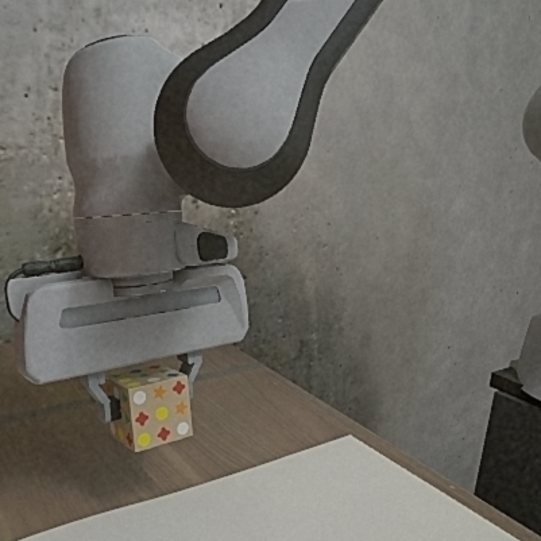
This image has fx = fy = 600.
Going straight from the cube at pixel (142, 406) to point (111, 455) covers 0.144m.
Going straight from point (532, 240) to point (182, 456) covers 1.240m.
Going straight from point (16, 70) to point (476, 14) covers 0.905m.
Going straight from point (203, 293) to point (16, 301) covers 0.154m.
From the viewpoint of this photo, the cube at pixel (142, 406) is 0.476m away.
